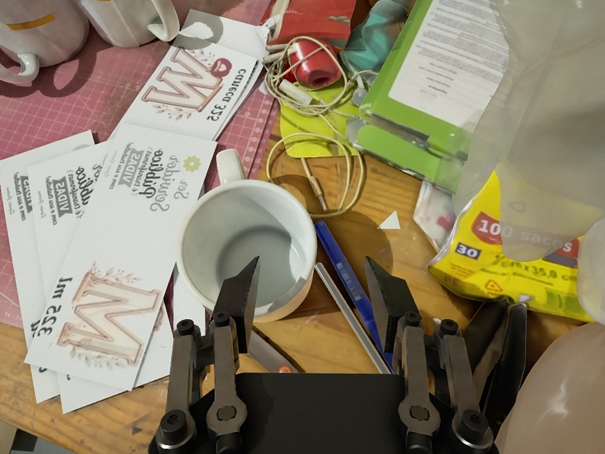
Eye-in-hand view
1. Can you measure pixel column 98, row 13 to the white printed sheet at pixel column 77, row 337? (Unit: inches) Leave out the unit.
11.1
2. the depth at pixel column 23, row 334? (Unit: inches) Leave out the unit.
11.6
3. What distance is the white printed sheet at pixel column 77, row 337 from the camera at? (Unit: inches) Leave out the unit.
11.2
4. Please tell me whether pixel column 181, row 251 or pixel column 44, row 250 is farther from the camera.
pixel column 44, row 250
